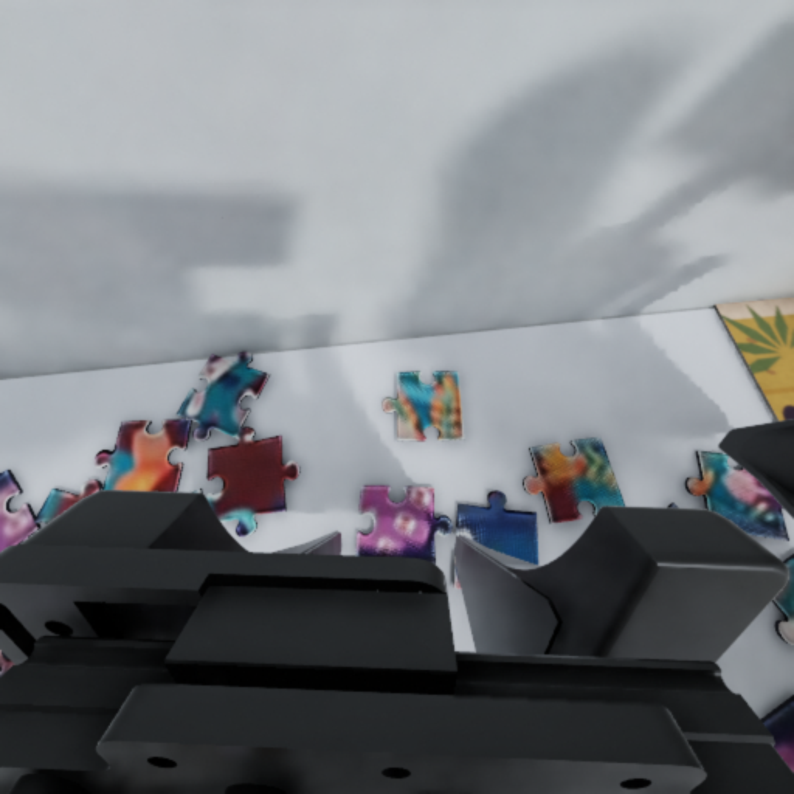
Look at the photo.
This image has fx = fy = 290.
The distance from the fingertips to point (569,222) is 173mm.
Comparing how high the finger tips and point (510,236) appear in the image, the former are lower.
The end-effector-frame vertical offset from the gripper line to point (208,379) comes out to 57mm up.
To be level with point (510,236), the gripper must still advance 52mm.
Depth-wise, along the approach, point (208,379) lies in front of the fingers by 77mm.
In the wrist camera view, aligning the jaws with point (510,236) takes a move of 52mm right and 140mm up.
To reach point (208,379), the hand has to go left.
